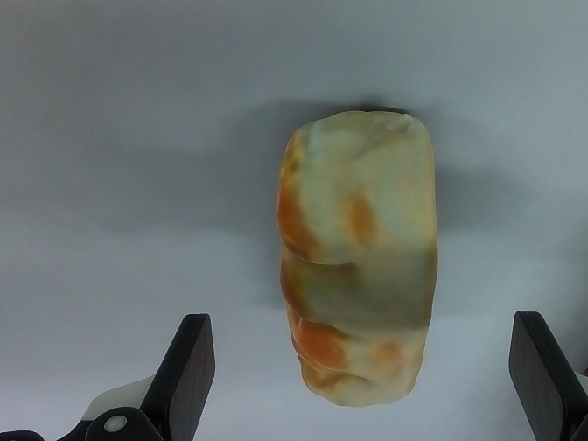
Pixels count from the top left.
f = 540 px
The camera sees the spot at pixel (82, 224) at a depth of 22.7 centimeters.
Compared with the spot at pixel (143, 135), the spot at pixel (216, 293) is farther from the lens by 6.0 centimeters.
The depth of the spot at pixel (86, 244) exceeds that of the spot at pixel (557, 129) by 5.8 centimeters.
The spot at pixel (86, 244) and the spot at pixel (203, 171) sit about 6.8 centimeters from each other.
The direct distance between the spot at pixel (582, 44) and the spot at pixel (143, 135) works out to 14.7 centimeters.
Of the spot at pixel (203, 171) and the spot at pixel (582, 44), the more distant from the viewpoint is the spot at pixel (203, 171).
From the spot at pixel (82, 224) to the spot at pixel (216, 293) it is 6.4 centimeters.
